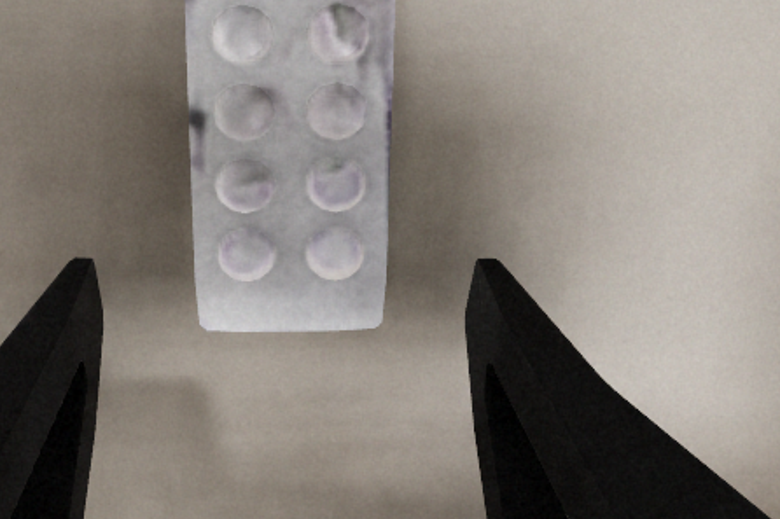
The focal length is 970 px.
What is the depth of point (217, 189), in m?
0.171
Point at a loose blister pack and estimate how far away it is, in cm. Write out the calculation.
Position in the image: (256, 74)
Opposite edges: (188, 110), (391, 110)
Size in pixels = 391 - 188 = 203 px
True size ≈ 3.5 cm
Depth = focal length × true size / size in pixels = 970 × 3.5 / 203 = 16.7 cm
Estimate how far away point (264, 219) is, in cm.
17.5
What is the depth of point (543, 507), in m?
0.127
